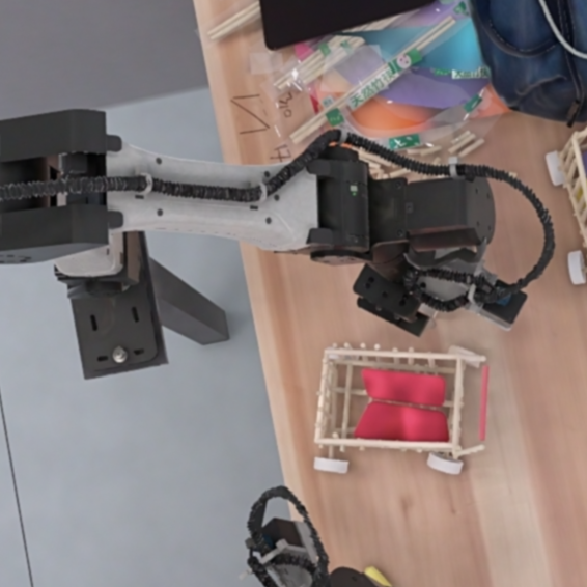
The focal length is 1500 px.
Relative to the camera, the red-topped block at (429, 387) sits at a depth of 1.3 m.
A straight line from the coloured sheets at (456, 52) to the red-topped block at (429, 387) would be 0.3 m long.
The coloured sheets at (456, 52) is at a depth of 1.4 m.
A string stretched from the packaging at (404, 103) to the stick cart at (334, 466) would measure 0.3 m.
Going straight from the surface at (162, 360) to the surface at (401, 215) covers 0.4 m.
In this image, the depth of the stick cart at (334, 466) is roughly 1.4 m.
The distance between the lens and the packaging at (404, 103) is 1.4 m.
